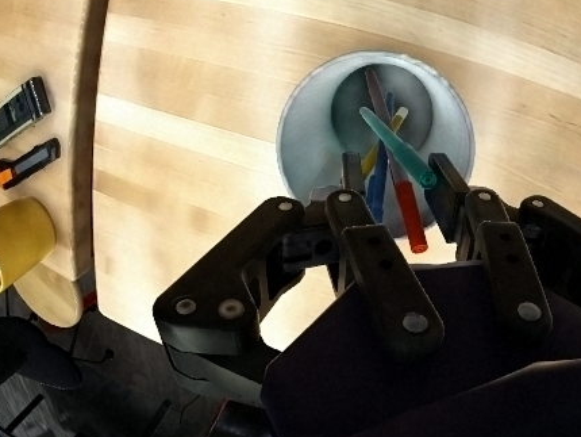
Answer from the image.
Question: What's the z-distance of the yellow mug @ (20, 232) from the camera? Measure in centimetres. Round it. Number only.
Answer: 38

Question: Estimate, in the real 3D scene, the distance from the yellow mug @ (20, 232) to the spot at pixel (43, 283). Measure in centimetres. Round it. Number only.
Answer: 76

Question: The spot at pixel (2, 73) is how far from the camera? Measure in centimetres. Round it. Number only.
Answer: 37

